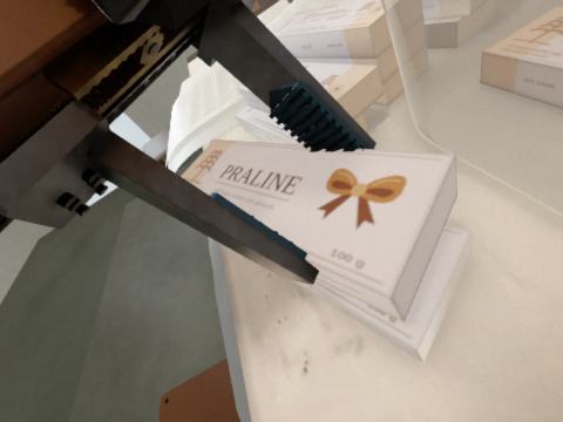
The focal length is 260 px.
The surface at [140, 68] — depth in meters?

0.079

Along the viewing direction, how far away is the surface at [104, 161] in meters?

0.065

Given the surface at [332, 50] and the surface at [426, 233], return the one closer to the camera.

surface at [426, 233]

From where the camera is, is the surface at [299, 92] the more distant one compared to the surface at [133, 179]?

Yes.

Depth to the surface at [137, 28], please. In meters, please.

0.067

